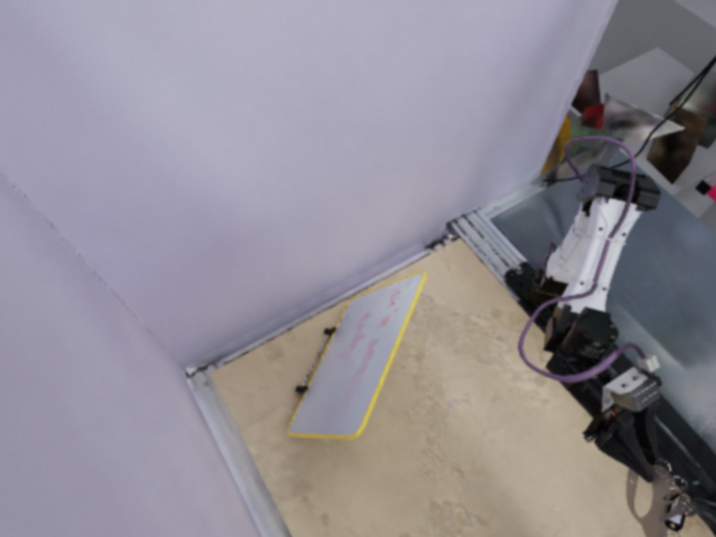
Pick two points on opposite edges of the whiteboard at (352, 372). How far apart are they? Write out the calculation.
True span ≈ 34.9 cm
Opposite edges: (321, 437), (397, 279)
Span in pixels = √((397 − 321)² + (437 − 279)²) = 175 px
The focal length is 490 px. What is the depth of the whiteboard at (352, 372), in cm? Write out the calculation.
Depth = focal length × true span ÷ span in pixels = 490 × 34.9 ÷ 175 = 97.7 cm
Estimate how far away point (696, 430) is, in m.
1.017
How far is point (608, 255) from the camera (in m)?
0.749
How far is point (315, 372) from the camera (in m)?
1.066
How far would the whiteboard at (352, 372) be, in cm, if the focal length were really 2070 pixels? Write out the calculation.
Depth = focal length × true span ÷ span in pixels = 2070 × 34.9 ÷ 175 = 412.8 cm
